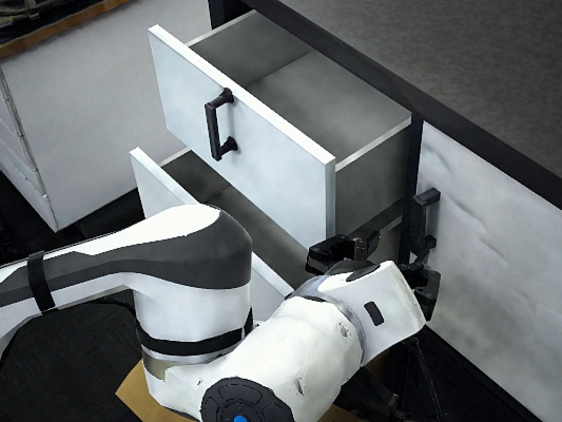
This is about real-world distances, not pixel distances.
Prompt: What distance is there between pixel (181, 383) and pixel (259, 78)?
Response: A string stretched from pixel (181, 383) to pixel (259, 78) would measure 23.9 inches.

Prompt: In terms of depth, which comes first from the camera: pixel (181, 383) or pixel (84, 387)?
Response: In the depth comparison of pixel (181, 383) and pixel (84, 387), the closer one is pixel (181, 383).

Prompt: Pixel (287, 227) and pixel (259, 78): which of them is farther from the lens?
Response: Measured from the camera, the farther of pixel (287, 227) and pixel (259, 78) is pixel (259, 78).

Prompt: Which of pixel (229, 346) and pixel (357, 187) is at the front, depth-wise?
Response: Comparing how far pixel (229, 346) and pixel (357, 187) are from the camera, the nearer is pixel (229, 346).

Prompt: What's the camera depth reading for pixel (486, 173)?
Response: The image puts pixel (486, 173) at a depth of 32.2 inches.

